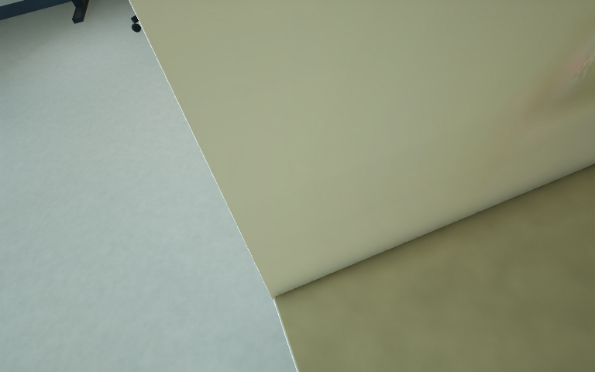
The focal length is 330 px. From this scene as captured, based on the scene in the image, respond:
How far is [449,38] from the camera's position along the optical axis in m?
0.155

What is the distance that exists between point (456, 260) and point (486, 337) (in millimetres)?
58

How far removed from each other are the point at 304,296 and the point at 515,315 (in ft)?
0.488

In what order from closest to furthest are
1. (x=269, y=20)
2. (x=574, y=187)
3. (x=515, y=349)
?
(x=269, y=20)
(x=515, y=349)
(x=574, y=187)

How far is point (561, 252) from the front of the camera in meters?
0.255

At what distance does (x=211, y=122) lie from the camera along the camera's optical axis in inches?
5.58

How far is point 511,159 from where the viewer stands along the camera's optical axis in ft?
0.820

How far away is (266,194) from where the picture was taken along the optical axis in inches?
7.22

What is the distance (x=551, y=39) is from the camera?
179 mm

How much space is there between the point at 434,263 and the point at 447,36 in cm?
17.5

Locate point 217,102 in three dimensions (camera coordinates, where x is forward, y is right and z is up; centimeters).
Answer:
(13.7, -3.3, 3.4)

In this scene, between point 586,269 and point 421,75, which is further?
point 586,269

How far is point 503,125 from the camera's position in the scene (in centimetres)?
21.7

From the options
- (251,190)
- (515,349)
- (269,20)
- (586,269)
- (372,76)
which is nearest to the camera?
(269,20)

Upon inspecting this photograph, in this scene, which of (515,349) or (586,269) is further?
(586,269)

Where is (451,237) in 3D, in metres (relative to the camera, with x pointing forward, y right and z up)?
(0.276, 0.128, -0.043)

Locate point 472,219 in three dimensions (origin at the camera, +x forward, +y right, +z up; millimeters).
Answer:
(285, 151, -29)

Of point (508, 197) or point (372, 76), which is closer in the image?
point (372, 76)

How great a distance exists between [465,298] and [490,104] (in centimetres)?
13.8

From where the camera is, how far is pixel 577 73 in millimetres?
207

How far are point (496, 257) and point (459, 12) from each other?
19.3cm

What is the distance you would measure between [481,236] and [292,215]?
6.74 inches

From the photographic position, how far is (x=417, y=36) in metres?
0.148
